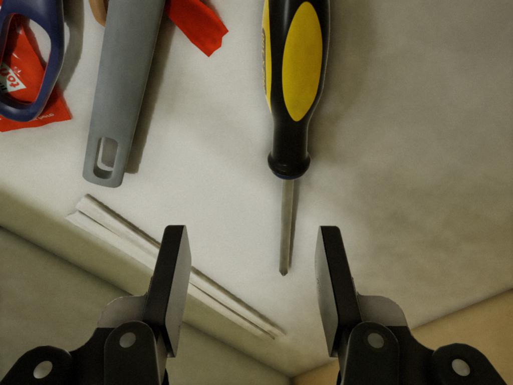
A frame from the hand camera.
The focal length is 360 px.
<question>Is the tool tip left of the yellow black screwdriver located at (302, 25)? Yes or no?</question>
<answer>yes</answer>
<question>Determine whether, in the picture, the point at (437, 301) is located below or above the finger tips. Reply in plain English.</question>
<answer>In the picture, the point at (437, 301) is below the finger tips.</answer>
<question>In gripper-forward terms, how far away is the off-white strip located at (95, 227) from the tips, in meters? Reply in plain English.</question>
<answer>In the pointing direction, the distance still to close between the jaws and the off-white strip located at (95, 227) is 0.078 m.</answer>
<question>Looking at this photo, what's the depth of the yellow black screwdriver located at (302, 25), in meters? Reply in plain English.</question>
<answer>The photo places the yellow black screwdriver located at (302, 25) at a depth of 0.136 m.</answer>
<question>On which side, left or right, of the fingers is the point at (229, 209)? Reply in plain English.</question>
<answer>Measured against the claw, the point at (229, 209) lies left.</answer>
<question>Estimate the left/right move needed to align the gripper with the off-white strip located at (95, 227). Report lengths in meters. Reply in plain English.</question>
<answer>I need to move sideways to line up with the off-white strip located at (95, 227), and the move is 0.106 m left.</answer>
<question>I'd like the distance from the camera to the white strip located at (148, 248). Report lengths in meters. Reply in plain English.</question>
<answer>The photo places the white strip located at (148, 248) at a depth of 0.253 m.</answer>
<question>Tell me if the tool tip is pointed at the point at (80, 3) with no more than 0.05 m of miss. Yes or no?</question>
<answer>no</answer>
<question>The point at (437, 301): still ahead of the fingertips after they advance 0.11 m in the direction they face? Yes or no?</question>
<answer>no</answer>
